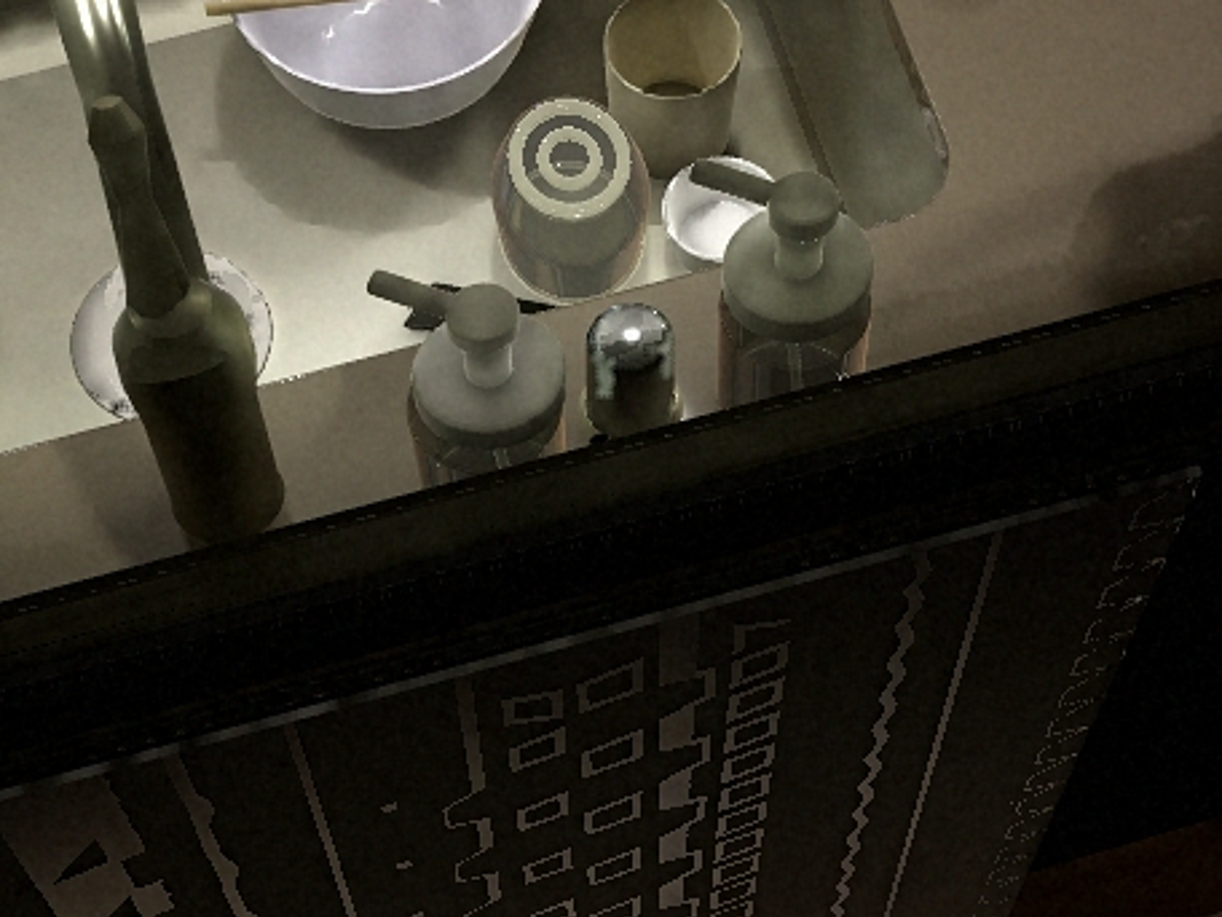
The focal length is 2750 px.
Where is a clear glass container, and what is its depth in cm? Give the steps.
Location: (598, 218)
Edges: (494, 214), (648, 183)
Span in the image = √((648 - 494)² + (214 - 183)²) = 157 px
Real span ≈ 8.3 cm
Distance from the camera = focal length · real span / span in the image = 2750 · 8.3 / 157 = 145.4 cm
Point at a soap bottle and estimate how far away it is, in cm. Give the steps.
Location: (765, 336)
Edges: (720, 283), (873, 264)
Span in the image = √((873 - 720)² + (283 - 264)²) = 154 px
Real span ≈ 6.2 cm
Distance from the camera = focal length · real span / span in the image = 2750 · 6.2 / 154 = 110.7 cm
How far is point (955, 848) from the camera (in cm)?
168.9
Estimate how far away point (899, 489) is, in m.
1.169
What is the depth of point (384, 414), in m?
1.221
